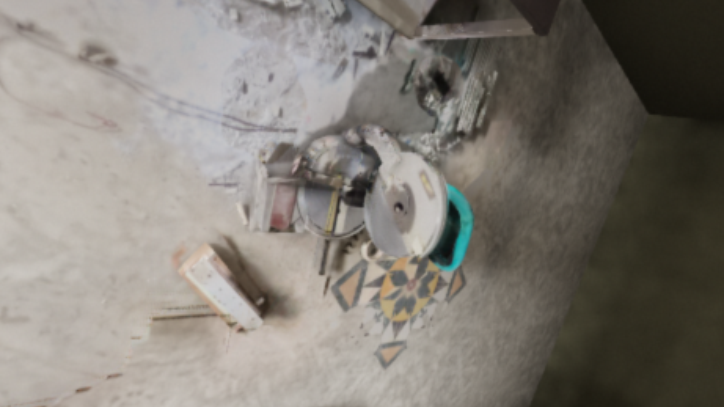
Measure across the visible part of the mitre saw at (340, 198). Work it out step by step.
Physical size ≈ 62.3 cm
Opposite edges: (251, 201), (464, 196)
Apparent size = √((464 - 251)² + (201 - 196)²) = 213 px
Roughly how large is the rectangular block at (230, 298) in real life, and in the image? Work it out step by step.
Physical size ≈ 28.7 cm
Opposite edges: (190, 256), (257, 327)
Apparent size = √((257 - 190)² + (327 - 256)²) = 98 px
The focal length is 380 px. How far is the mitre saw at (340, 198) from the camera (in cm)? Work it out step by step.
Depth = focal length · physical size / apparent size = 380 · 62.3 / 213 = 111.1 cm
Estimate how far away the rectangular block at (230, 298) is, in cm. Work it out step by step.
Depth = focal length · physical size / apparent size = 380 · 28.7 / 98 = 111.3 cm
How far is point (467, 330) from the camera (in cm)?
227.1
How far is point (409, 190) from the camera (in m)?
1.015
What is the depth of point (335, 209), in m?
1.251
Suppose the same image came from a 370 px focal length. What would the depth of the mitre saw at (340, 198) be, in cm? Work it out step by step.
Depth = focal length · physical size / apparent size = 370 · 62.3 / 213 = 108.2 cm
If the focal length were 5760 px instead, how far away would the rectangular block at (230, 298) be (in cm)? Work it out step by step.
Depth = focal length · physical size / apparent size = 5760 · 28.7 / 98 = 1686.9 cm
